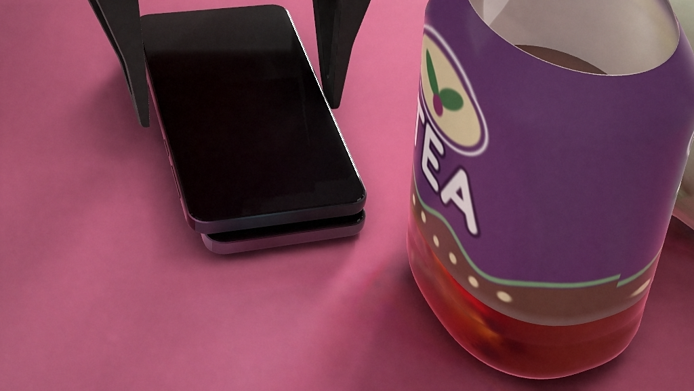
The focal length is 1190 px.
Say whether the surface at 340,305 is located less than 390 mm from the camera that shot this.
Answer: no
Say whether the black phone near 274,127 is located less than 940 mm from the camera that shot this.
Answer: yes
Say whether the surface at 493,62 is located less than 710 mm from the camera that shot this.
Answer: yes
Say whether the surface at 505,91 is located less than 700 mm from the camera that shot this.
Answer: yes
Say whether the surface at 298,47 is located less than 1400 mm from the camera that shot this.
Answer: yes
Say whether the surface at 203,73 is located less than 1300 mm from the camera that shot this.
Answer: yes
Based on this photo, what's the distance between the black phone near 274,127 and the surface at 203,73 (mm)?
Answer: 51 mm
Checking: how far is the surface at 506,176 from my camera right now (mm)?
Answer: 411 mm
